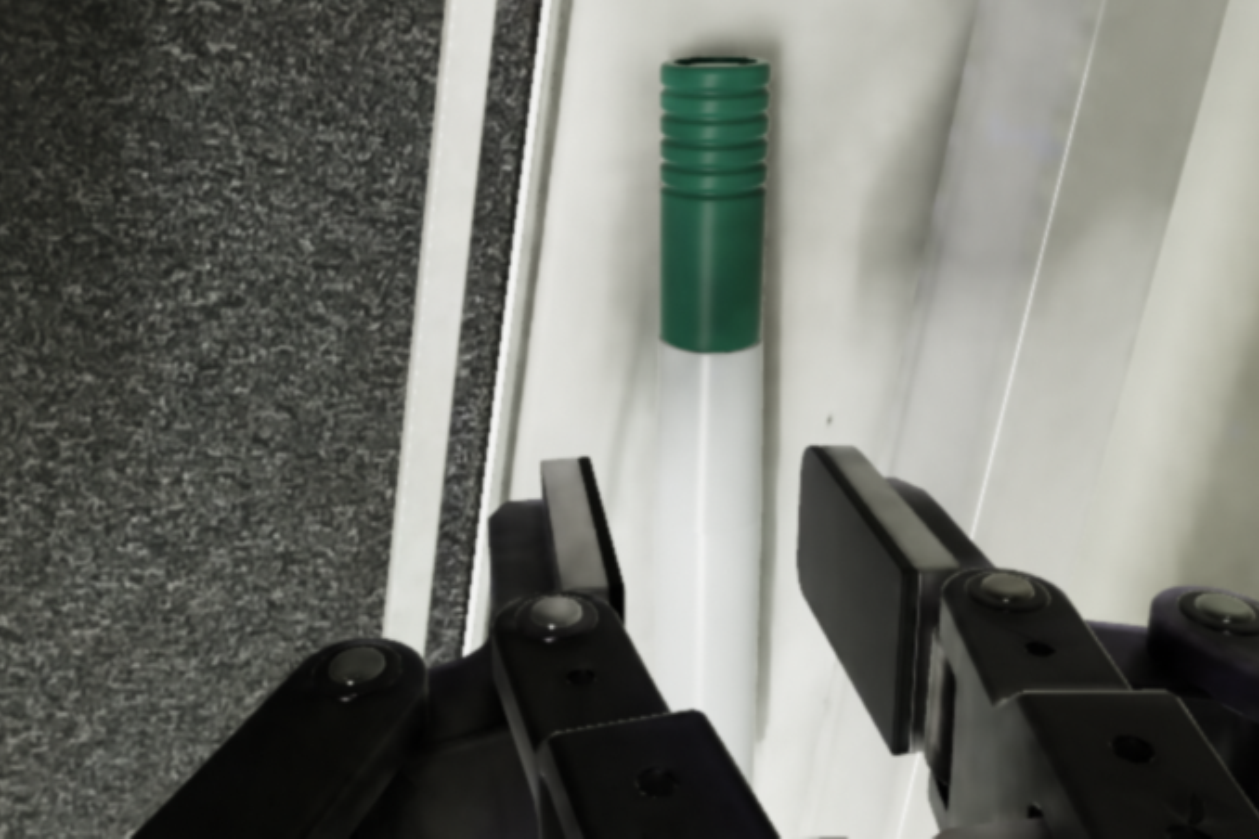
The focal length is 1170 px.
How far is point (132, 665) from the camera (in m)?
0.894
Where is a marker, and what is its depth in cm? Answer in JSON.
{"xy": [702, 613], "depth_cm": 18.8}
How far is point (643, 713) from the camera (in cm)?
9.4
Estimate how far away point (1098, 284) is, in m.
0.179
